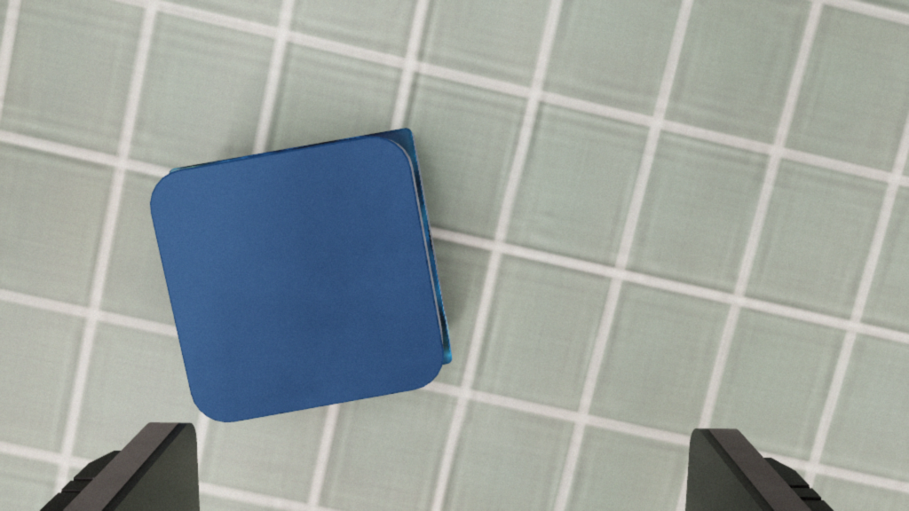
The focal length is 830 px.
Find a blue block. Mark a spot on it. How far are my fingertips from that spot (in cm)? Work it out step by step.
Where the fingertips would meet: at (443, 463), depth ≈ 15.0 cm
Blue block: at (304, 234), depth ≈ 19.2 cm
Forward = object depth − fingertip depth = 19.2 − 15.0 = 4.2 cm
Right of the fingertips ≈ -3.3 cm
Down from the fingertips ≈ -4.2 cm
Distance = √(forward² + right² + down²) = √(4.2² + (-3.3)² + (-4.2)²) = 6.8 cm
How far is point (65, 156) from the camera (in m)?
0.248
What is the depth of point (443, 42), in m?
0.247
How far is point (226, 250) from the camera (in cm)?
19.2
